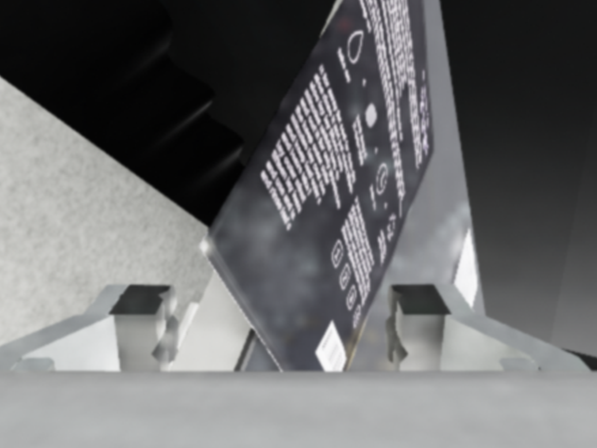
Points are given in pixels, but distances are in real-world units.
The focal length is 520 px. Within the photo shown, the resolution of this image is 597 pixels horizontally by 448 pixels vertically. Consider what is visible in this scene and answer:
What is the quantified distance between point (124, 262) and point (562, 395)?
1244mm

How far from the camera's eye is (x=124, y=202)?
1193 millimetres

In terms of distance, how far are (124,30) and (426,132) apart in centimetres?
81.4

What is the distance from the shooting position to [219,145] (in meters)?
1.272

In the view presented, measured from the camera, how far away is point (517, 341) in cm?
9.2

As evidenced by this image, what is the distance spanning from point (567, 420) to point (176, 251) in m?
1.369

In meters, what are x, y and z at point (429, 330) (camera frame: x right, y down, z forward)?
(0.026, 0.021, 0.104)

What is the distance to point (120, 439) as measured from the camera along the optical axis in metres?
0.057

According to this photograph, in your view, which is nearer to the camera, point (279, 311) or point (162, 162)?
point (279, 311)

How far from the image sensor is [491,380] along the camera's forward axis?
67mm

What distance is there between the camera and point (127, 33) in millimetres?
943

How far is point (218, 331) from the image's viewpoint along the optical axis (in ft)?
0.574

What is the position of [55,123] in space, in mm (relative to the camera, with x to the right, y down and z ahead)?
(-471, -195, 1003)

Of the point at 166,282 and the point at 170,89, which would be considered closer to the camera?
the point at 170,89

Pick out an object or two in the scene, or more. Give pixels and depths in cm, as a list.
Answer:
- packet [276, 258]: 16.5 cm

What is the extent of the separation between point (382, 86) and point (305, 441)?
0.181m

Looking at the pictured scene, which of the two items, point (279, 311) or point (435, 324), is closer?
point (435, 324)

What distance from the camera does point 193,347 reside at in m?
0.175
